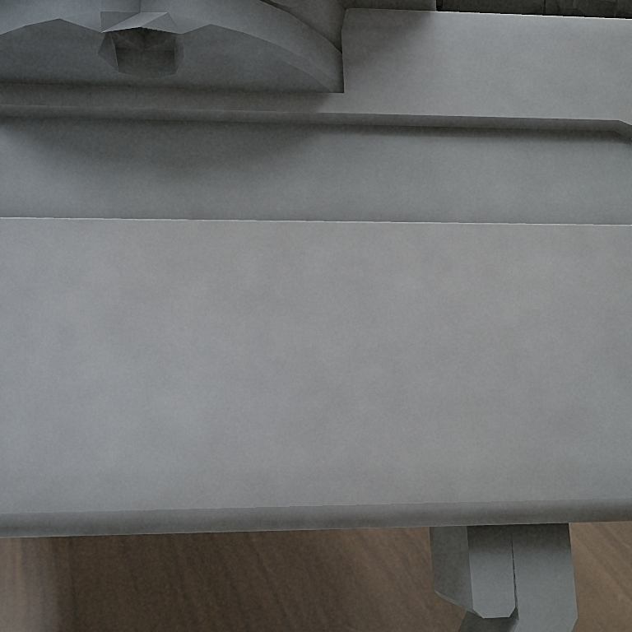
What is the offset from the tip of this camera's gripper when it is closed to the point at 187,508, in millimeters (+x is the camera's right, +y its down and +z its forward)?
(-10, -44, 13)

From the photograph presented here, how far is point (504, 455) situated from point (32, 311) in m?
0.061

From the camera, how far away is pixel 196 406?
88mm

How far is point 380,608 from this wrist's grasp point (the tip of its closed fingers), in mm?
213

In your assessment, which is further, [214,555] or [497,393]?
[214,555]

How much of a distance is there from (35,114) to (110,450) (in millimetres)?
47

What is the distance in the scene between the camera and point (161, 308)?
0.300 feet

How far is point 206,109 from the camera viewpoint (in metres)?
0.099

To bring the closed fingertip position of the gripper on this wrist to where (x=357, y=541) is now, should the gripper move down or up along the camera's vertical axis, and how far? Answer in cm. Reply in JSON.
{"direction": "down", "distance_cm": 2.8}

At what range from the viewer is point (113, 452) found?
86 millimetres

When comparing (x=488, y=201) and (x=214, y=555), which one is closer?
(x=488, y=201)

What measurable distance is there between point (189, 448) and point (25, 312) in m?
0.026

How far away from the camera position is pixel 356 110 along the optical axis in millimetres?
101

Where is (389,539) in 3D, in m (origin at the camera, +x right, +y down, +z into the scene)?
(0.031, 0.094, 0.308)

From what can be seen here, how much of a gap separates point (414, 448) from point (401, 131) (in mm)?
45

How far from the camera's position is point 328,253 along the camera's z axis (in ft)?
0.312

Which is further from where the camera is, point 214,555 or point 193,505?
point 214,555

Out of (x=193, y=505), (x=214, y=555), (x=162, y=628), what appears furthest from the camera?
(x=214, y=555)

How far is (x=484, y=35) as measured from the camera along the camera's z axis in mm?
105

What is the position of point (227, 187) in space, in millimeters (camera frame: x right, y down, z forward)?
(-12, -17, 99)

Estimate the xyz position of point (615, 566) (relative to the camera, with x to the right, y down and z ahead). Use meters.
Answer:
(0.124, 0.104, 0.302)

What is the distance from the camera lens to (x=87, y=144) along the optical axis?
99mm

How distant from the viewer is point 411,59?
10.3 cm

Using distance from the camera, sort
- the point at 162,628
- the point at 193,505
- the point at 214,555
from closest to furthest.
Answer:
the point at 193,505, the point at 162,628, the point at 214,555

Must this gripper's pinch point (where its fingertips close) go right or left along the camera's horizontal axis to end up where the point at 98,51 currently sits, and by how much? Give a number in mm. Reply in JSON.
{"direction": "left", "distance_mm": 22}

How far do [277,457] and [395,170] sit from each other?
43mm

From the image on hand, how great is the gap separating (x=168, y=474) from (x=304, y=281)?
2.9cm
